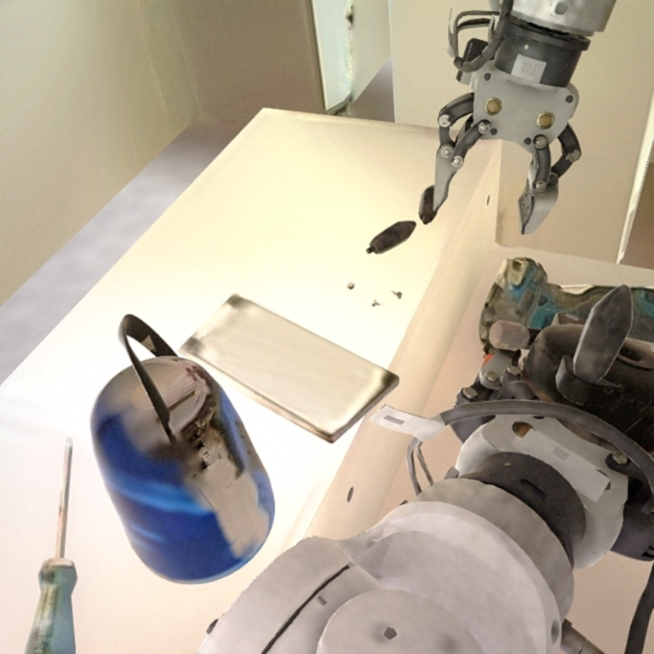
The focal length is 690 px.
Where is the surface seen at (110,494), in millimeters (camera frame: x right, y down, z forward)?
(-122, 94, 390)

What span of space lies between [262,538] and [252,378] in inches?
5.23

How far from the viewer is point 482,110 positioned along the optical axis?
507mm

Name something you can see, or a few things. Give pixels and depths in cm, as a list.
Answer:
- grey rectangular slab (267,341): 55.7 cm
- blue rounded cylinder (172,508): 37.7 cm
- green handled screwdriver (48,611): 40.3 cm

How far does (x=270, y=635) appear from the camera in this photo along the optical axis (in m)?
0.207

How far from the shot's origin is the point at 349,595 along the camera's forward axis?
220mm

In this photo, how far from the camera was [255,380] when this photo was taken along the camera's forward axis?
1.735 ft

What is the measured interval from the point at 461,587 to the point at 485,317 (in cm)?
47.2

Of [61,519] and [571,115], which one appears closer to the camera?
[61,519]

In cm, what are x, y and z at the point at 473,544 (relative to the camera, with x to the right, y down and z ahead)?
(5.3, 7.9, 25.1)

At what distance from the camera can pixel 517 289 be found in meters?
0.713

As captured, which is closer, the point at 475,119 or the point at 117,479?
the point at 117,479

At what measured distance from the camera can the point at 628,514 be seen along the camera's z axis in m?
0.317

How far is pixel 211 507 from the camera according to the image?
1.273 feet

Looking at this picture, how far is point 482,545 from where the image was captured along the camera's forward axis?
0.250 metres

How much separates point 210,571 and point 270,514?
50mm

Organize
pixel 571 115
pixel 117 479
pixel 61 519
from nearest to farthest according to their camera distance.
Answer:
1. pixel 117 479
2. pixel 61 519
3. pixel 571 115

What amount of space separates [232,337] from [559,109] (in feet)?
0.989
